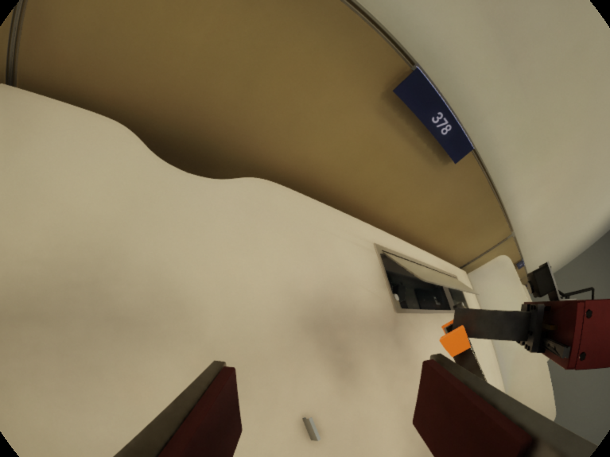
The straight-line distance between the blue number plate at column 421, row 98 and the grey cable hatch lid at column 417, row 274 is 28.8cm.
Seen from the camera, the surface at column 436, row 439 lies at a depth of 4.1cm.
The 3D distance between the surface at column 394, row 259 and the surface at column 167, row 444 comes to 46.1cm.
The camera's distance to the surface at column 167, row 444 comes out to 2.5cm.
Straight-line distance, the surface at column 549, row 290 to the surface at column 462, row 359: 9.6cm.
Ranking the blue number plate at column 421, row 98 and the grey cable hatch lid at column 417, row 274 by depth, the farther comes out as the grey cable hatch lid.
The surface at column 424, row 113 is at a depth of 32.2cm.
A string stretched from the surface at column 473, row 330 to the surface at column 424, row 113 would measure 30.3cm.
